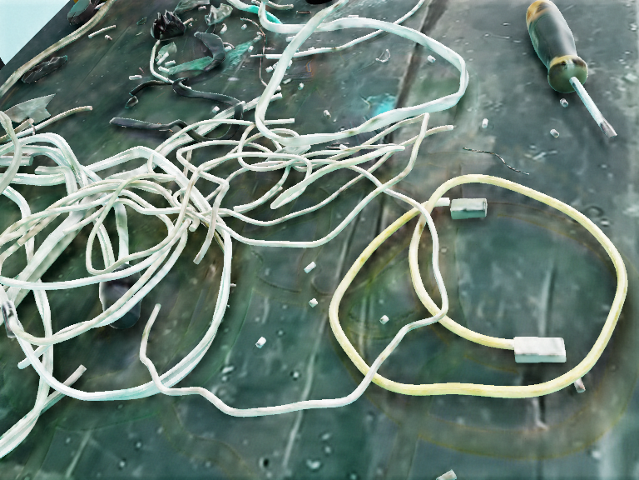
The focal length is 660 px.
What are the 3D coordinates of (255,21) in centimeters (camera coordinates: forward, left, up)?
(69.7, 6.8, 22.9)

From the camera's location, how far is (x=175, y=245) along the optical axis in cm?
47.7

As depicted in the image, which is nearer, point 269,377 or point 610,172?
point 269,377

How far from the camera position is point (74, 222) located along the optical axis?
0.498 metres

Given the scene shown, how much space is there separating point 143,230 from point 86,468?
7.45 inches

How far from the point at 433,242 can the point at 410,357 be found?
0.071m

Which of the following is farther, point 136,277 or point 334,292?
point 136,277

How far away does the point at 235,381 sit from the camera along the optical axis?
1.243ft

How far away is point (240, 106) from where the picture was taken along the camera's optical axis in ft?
1.867

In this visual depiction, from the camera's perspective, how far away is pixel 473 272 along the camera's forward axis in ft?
1.270

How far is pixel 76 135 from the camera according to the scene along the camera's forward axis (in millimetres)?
630

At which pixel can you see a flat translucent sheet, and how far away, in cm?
(25, 110), 69.3 cm

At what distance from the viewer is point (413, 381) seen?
348 mm

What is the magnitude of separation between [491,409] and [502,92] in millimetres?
265

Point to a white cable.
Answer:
(46, 374)

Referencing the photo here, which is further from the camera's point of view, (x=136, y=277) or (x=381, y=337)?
(x=136, y=277)

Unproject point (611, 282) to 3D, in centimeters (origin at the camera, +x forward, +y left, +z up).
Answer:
(35.8, -15.7, -2.3)

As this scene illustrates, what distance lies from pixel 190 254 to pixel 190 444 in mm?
149

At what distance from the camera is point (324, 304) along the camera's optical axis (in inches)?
15.78
